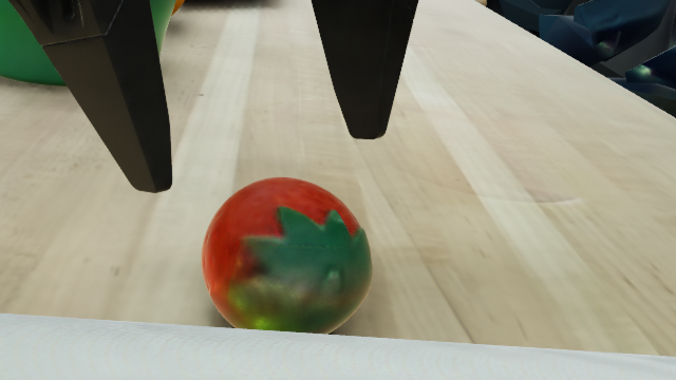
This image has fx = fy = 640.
how far is it the red strawberry seen at (250,255) to the point at (504,244)
1. 9.1in
2. 4.8in
=> 2. 4.8in
Is the red strawberry seen at (250,255) at less than 9in from the camera?
1. Yes
2. No
=> 1. Yes
How long would a straight line from the point at (98,187) to the point at (120,48) be?
1. 12.6in
2. 5.1in
3. 8.0in
4. 19.9in
=> 2. 5.1in
